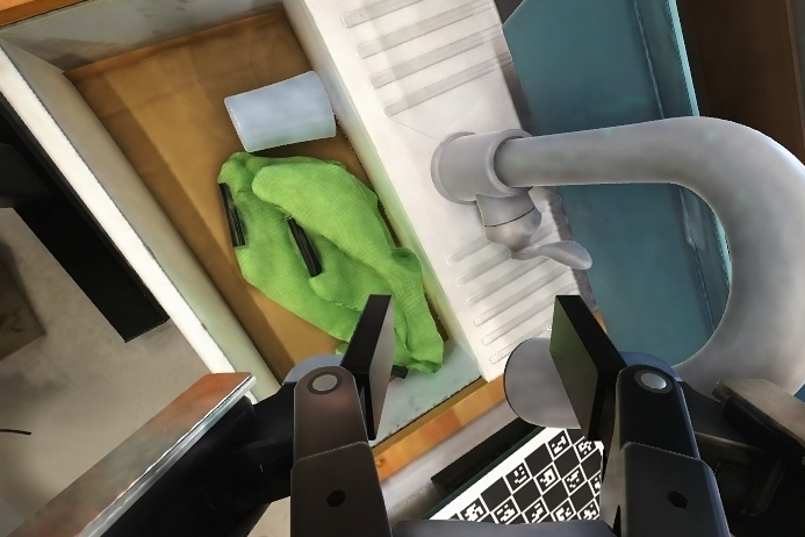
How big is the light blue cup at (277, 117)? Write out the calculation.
True span ≈ 6.8 cm
Opposite edges: (236, 130), (329, 101)
Span in the image = sqrt((329 - 236)^2 + (130 - 101)^2) = 97 px
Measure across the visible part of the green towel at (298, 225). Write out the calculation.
True span ≈ 18.9 cm
Opposite edges: (218, 175), (428, 308)
Span in the image = sqrt((428 - 218)^2 + (308 - 175)^2) = 249 px
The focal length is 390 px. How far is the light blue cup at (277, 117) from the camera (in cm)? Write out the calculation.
Distance from the camera = focal length * true span / span in the image = 390 * 6.8 / 97 = 27.3 cm
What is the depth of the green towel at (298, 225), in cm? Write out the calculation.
Distance from the camera = focal length * true span / span in the image = 390 * 18.9 / 249 = 29.6 cm
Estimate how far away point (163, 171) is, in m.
0.287
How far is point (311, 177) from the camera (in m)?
0.293
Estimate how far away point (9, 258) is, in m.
0.636
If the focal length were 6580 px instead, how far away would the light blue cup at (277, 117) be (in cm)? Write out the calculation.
Distance from the camera = focal length * true span / span in the image = 6580 * 6.8 / 97 = 461.3 cm
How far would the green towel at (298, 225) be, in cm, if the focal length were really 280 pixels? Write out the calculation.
Distance from the camera = focal length * true span / span in the image = 280 * 18.9 / 249 = 21.3 cm
